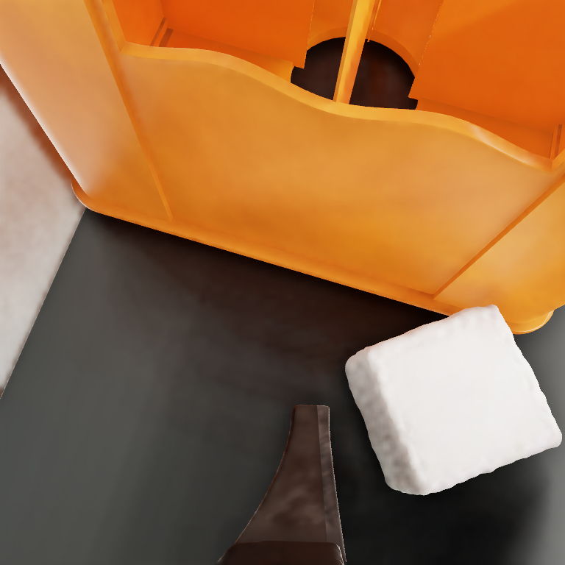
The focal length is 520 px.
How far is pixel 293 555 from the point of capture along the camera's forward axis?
63 millimetres

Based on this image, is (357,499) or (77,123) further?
(357,499)

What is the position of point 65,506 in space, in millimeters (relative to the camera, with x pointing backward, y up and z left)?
(-123, -53, 51)

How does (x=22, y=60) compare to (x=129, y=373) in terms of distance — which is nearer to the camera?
(x=22, y=60)

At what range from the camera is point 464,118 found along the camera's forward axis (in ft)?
0.515

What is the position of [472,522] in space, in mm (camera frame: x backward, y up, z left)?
(-126, -58, -46)

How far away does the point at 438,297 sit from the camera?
13.1 centimetres

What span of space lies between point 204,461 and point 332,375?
0.038 m

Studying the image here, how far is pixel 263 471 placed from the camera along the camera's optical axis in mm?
127

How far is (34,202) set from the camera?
0.410 feet

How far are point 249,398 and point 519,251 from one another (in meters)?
0.073

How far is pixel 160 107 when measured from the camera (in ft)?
0.295

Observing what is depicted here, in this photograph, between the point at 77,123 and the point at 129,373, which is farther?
the point at 129,373

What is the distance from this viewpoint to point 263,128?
0.284 feet

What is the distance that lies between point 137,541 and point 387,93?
144 millimetres

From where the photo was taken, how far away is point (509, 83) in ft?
0.474

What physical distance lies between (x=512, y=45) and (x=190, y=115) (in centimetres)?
9.2
